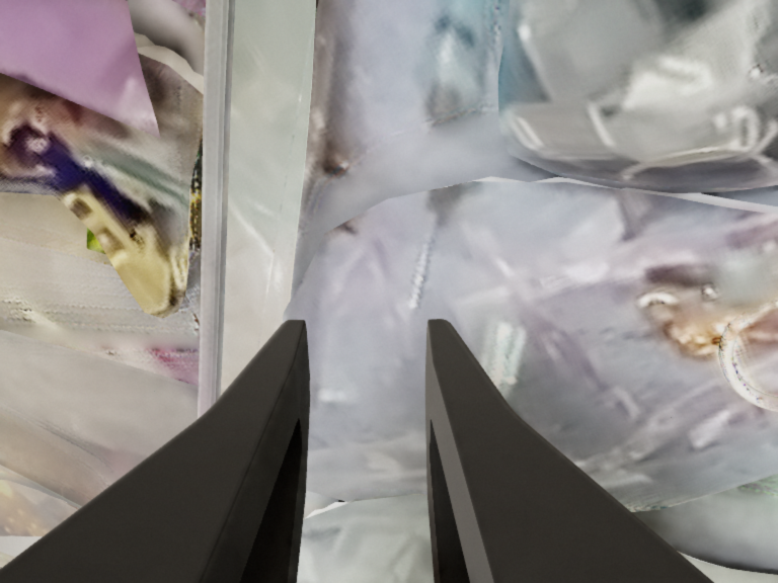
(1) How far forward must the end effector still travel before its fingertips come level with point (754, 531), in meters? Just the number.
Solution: 0.050
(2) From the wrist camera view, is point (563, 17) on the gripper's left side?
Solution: No
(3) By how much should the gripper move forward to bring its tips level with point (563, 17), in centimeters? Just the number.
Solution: 5.2
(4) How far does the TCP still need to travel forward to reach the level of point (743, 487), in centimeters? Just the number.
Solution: 5.3
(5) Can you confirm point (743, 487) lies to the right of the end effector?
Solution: Yes
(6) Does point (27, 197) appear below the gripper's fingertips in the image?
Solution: No
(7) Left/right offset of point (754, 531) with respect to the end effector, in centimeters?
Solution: right 9.9
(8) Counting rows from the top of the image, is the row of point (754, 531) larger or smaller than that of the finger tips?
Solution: Larger
